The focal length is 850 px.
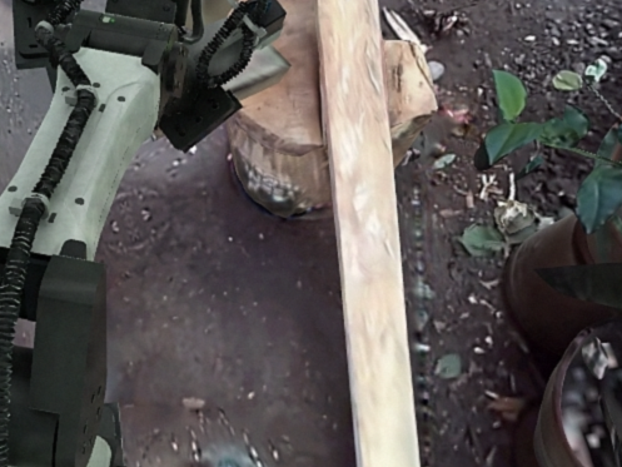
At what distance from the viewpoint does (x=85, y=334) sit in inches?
15.44

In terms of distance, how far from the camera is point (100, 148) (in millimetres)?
467

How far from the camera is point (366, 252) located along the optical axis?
38.26 inches

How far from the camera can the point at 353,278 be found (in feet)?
3.17

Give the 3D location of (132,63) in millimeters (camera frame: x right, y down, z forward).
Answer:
(-113, -107, 525)

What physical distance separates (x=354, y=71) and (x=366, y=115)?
0.05 m

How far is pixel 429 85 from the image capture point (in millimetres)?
1027

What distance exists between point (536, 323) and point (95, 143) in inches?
32.02

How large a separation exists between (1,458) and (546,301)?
2.842 ft

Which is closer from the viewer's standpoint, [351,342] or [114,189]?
[114,189]

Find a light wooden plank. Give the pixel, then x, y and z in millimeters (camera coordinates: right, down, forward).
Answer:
(378, 261), at (77, 31, 975)

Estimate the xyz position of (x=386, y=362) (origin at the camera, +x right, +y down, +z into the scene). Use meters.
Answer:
(0.085, 0.147, 0.975)

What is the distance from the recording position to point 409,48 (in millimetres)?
1046

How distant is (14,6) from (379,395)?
631 mm

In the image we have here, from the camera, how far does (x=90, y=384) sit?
42.1 cm

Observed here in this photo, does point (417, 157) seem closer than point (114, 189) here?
No

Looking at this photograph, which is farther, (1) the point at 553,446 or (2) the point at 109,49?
(1) the point at 553,446

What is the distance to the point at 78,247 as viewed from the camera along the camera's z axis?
407 millimetres
